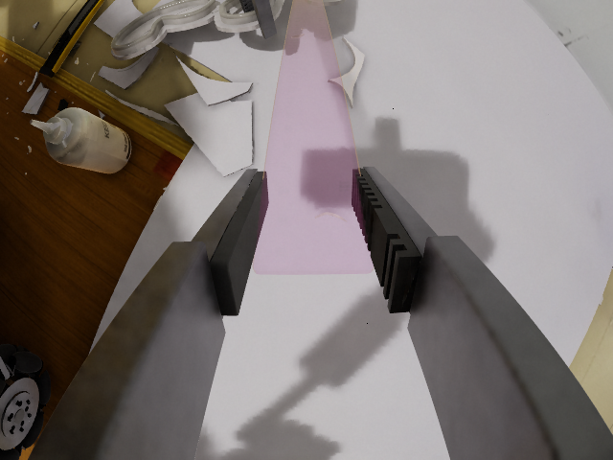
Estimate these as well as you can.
Between the pink plastic ruler at column 314, row 150 and the white foam offcut at column 217, row 136, the lens is nearest to the pink plastic ruler.
Checking the yellow utility knife at column 63, row 49 against the white glue bottle at column 81, row 147, the farther from the camera turns out to be the yellow utility knife.
From where the picture was taken, the surface at column 15, row 133 is about 26 cm away.
The white wavy strip at column 150, row 24 lies at roughly 25 cm from the camera.
Of the white curved foam scrap at column 124, row 78 and the surface at column 550, row 99, the lower depth value goes to the white curved foam scrap at column 124, row 78.
The distance of the white foam offcut at column 217, row 136 from the white wavy strip at column 150, row 24 is about 16 cm.
Relative to the camera, the curved foam wedge at column 212, row 90 sits at a depth of 29 cm.
The distance from the camera to the surface at column 135, row 34 is 24 cm.
